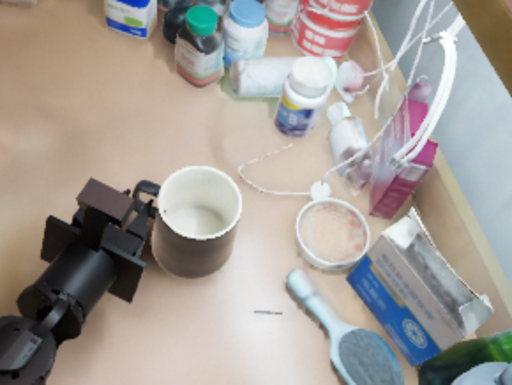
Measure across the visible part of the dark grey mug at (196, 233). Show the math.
Actual span ≈ 12.4 cm
Edge pixels: (178, 170), (208, 275)
Apparent span = √((208 - 178)² + (275 - 170)²) = 109 px
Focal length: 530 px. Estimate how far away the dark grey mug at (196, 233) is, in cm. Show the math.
Distance = focal length × actual span / apparent span = 530 × 12.4 / 109 = 60.3 cm
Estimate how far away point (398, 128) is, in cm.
66.4
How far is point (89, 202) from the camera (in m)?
0.450
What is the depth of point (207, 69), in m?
0.739
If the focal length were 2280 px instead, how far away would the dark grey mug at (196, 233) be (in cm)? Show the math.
Distance = focal length × actual span / apparent span = 2280 × 12.4 / 109 = 259.4 cm
